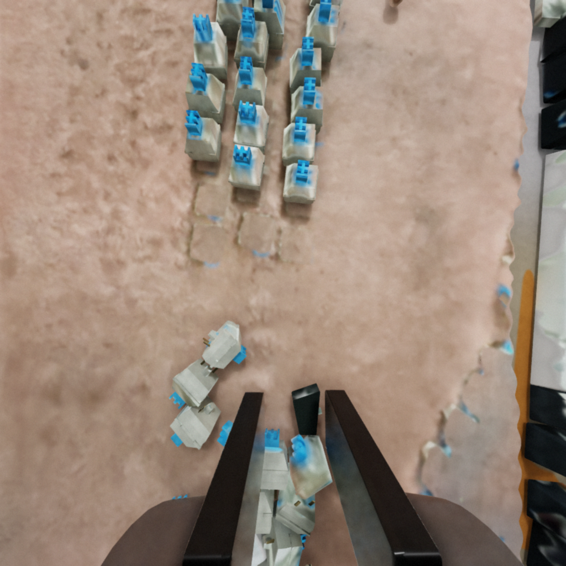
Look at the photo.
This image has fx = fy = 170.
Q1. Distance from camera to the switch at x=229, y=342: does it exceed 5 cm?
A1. yes

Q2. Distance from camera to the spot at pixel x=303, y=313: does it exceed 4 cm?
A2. yes

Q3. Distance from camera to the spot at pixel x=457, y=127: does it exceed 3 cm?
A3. yes

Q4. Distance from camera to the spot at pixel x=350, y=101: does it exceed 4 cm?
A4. yes

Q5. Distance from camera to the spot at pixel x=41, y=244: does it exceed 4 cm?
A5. yes

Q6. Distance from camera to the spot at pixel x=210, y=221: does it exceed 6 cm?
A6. yes

